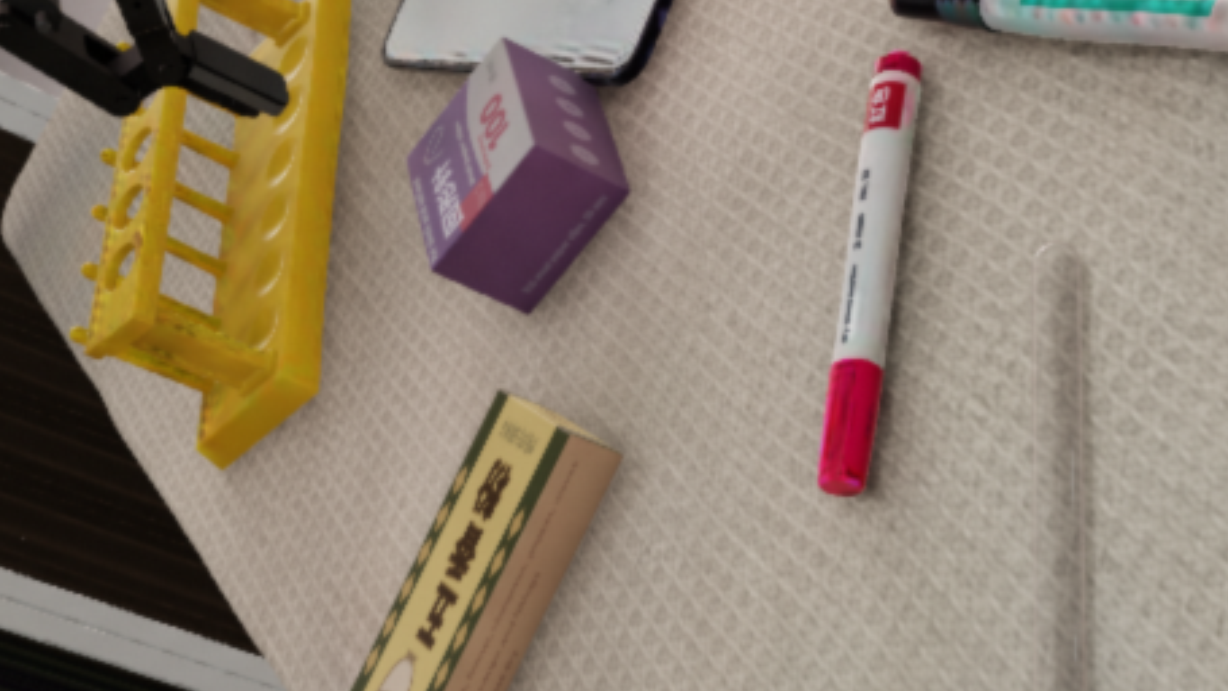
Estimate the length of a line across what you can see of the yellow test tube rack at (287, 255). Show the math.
Real size ≈ 9.6 cm
Opposite edges: (113, 181), (331, 217)
Apparent size = √((331 - 113)² + (217 - 181)²) = 221 px
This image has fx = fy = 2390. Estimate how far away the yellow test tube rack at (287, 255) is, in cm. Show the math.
Depth = focal length × real size / apparent size = 2390 × 9.6 / 221 = 103.8 cm
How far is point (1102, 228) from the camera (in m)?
0.655
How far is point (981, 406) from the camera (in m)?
0.665
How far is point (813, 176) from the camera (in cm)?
77.4
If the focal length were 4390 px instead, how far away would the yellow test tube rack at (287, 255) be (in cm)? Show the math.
Depth = focal length × real size / apparent size = 4390 × 9.6 / 221 = 190.7 cm
